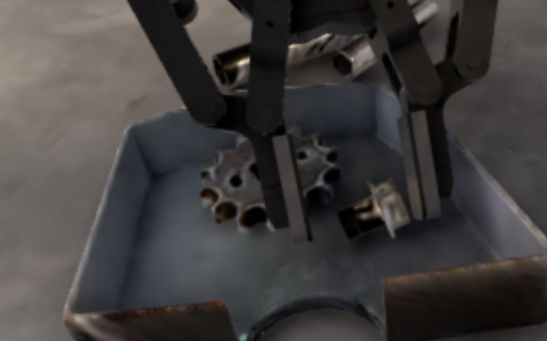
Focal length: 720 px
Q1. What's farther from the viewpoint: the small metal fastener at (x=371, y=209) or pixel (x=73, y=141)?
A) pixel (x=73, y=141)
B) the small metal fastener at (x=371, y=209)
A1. A

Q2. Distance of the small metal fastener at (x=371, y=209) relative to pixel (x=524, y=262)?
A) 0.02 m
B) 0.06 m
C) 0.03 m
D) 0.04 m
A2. B

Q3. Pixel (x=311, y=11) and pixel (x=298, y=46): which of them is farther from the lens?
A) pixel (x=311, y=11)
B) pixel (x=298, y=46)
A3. B

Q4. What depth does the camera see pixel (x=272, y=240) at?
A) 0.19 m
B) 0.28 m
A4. B

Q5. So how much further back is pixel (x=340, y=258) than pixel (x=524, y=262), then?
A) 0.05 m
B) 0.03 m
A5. A

